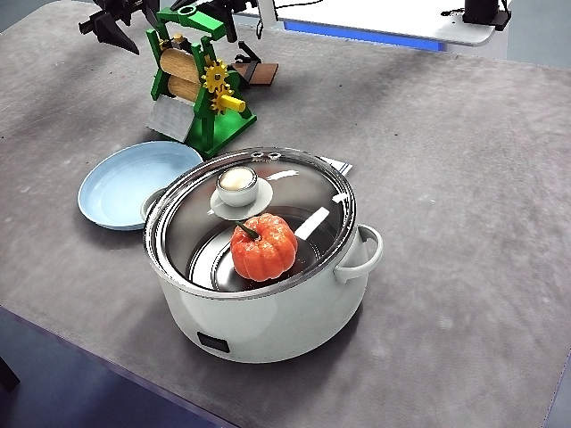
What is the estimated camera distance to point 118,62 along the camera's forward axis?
134.2 cm

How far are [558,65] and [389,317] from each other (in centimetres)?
194.0

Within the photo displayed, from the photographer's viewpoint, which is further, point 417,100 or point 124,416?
point 124,416

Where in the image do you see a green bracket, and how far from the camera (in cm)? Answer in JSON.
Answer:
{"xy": [168, 15], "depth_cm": 100.5}

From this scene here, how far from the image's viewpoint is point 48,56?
4.648 ft

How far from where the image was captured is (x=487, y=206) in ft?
2.857

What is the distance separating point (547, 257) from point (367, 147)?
0.326 m

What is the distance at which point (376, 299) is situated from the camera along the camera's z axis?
2.591 feet

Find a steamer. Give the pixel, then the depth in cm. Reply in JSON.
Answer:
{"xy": [301, 318], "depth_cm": 68.3}

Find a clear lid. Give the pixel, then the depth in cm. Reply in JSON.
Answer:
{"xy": [290, 214], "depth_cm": 68.9}

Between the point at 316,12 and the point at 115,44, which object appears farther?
the point at 316,12

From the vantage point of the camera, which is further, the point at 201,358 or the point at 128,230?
the point at 128,230

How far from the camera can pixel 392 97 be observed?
1.089 m

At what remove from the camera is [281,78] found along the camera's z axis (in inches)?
46.96

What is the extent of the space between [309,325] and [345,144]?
0.404 meters

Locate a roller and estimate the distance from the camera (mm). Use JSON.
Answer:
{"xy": [169, 64], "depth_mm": 1025}

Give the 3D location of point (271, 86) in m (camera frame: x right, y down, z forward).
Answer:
(-0.025, -0.232, 1.178)

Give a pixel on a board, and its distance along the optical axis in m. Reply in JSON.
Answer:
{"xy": [262, 74], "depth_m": 1.198}

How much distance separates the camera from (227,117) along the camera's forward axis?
1.109m

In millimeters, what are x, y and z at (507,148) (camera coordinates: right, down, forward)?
(323, -95, 948)

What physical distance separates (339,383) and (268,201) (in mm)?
214

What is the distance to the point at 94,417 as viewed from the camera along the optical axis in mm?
1620
